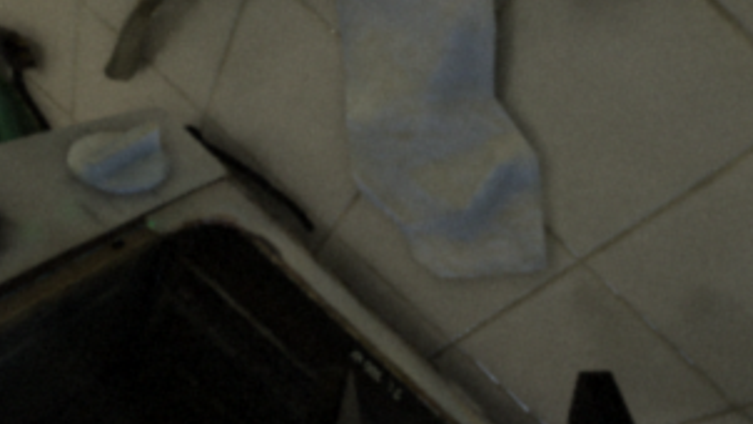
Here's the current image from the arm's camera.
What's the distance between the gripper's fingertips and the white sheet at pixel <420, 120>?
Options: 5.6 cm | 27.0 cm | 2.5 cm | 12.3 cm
12.3 cm
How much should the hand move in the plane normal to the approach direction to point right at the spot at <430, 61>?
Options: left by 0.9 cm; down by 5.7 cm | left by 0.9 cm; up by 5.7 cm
left by 0.9 cm; up by 5.7 cm
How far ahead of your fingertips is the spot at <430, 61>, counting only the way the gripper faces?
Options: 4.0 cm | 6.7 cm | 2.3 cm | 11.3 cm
11.3 cm
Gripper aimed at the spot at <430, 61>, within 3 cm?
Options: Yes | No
No
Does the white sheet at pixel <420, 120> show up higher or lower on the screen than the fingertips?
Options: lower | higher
higher
